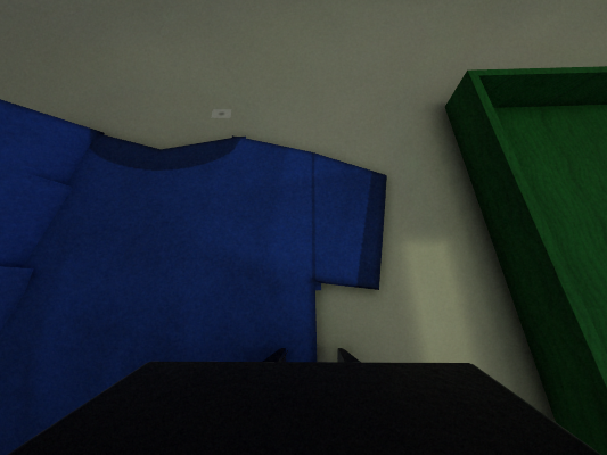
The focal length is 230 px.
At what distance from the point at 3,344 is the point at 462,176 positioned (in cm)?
37.1

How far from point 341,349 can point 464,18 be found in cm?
42.9

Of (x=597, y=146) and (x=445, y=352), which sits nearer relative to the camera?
(x=445, y=352)

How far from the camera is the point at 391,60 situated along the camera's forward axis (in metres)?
0.267

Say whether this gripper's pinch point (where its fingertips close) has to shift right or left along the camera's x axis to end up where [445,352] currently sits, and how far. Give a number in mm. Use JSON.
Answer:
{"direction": "right", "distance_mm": 92}

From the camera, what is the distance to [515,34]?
0.911ft

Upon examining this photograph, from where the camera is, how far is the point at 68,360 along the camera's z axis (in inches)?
6.28

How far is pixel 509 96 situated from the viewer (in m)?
0.215

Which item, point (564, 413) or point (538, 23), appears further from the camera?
point (538, 23)

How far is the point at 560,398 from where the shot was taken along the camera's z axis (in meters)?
0.131

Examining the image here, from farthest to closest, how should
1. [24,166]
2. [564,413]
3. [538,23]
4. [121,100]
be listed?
[538,23] → [121,100] → [24,166] → [564,413]

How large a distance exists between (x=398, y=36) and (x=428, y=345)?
34.8 cm

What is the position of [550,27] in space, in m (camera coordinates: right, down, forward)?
(0.322, -0.259, 0.281)

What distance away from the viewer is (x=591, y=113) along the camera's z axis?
22.0cm

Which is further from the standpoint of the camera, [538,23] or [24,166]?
[538,23]

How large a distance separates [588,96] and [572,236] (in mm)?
160

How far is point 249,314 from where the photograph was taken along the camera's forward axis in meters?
0.164

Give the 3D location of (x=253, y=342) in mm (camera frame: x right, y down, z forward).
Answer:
(-33, 78, 157)

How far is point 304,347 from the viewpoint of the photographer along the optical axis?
0.507ft

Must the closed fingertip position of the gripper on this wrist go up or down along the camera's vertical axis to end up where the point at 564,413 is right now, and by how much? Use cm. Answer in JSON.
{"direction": "down", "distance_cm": 3.5}

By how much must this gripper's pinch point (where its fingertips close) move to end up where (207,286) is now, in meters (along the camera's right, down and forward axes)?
(-0.076, -0.034, 0.033)

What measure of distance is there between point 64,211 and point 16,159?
0.161 ft

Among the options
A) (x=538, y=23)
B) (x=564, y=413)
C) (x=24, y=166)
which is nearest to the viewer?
(x=564, y=413)

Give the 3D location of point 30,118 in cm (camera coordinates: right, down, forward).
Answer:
(-22.5, -9.0, 20.3)

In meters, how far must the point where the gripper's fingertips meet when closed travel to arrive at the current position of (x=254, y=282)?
0.064

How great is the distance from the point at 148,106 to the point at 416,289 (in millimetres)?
315

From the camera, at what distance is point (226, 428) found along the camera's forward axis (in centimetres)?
1.9
